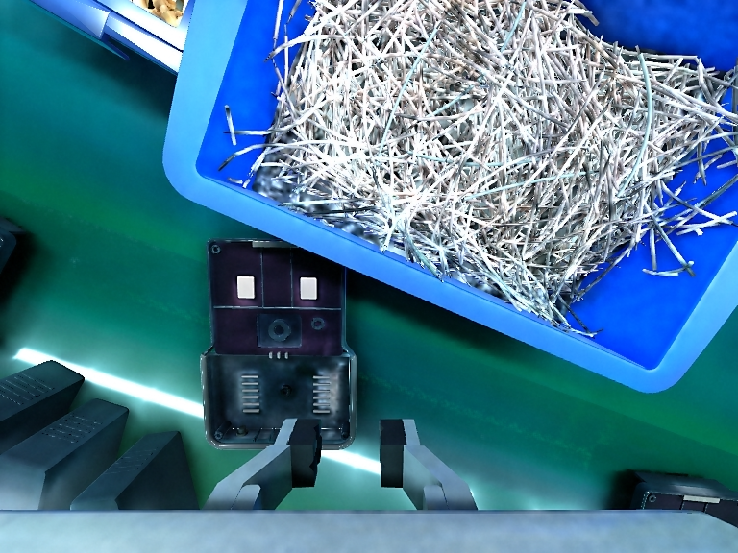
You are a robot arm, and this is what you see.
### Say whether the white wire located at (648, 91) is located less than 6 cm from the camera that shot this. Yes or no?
no

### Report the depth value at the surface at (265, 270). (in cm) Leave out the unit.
16.7

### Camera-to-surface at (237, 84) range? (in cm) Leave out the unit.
11.3

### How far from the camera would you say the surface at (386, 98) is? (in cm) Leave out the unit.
13.5

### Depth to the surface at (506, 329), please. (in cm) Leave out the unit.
12.2

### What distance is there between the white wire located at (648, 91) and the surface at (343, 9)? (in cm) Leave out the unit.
15.2

